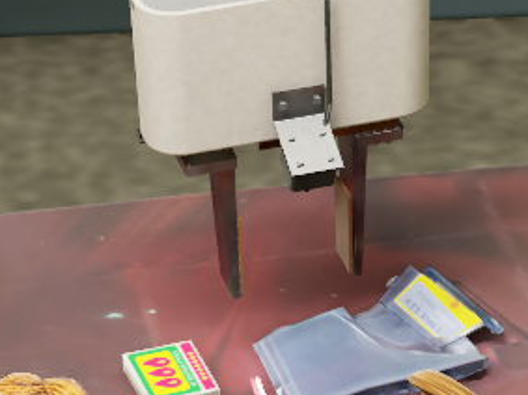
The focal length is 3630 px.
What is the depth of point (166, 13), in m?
1.786
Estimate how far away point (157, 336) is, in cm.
195.6
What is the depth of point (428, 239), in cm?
204.2
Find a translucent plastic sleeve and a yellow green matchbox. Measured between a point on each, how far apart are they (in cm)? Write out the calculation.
Translucent plastic sleeve: at (336, 349), depth ~ 192.2 cm
Yellow green matchbox: at (157, 379), depth ~ 190.3 cm
Difference across the image ~ 9.5 cm
Depth difference = 192.2 - 190.3 = 1.9 cm
Straight-line distance = sqrt(difference across the image**2 + depth difference**2) = sqrt(9.5**2 + 1.9**2) = 9.7 cm
